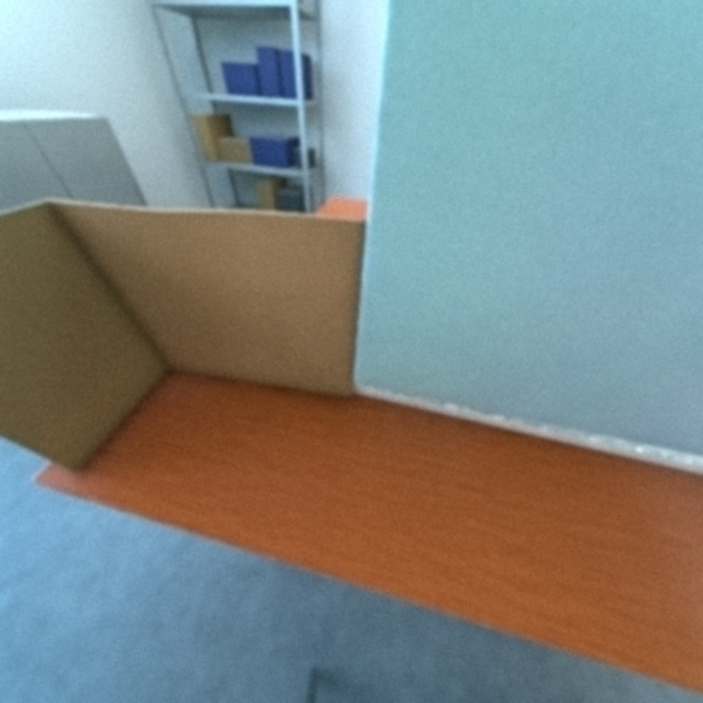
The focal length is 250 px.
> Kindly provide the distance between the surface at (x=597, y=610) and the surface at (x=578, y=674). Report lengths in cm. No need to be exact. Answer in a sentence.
In the real scene, the surface at (x=597, y=610) and the surface at (x=578, y=674) are separated by 87 centimetres, point to point.
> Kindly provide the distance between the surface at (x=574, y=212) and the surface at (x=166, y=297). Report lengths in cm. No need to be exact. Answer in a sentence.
In the real scene, the surface at (x=574, y=212) and the surface at (x=166, y=297) are separated by 28 centimetres, point to point.
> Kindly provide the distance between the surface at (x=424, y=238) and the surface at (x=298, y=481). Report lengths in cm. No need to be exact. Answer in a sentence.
In the real scene, the surface at (x=424, y=238) and the surface at (x=298, y=481) are separated by 21 centimetres, point to point.
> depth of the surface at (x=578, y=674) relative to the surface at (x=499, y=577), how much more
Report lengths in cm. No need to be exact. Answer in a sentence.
The range offset of the surface at (x=578, y=674) beyond the surface at (x=499, y=577) is 44 centimetres.
